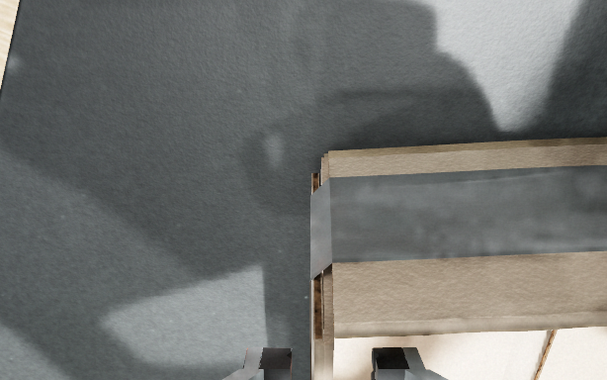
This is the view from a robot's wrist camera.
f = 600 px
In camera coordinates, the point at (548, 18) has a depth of 9 inches.
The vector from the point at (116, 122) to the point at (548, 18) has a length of 7 inches.
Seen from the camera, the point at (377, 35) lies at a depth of 9 inches.
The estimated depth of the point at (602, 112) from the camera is 10 inches.
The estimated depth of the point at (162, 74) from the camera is 9 inches.
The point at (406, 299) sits 7 inches from the camera.
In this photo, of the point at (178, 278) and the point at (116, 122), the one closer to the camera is the point at (116, 122).
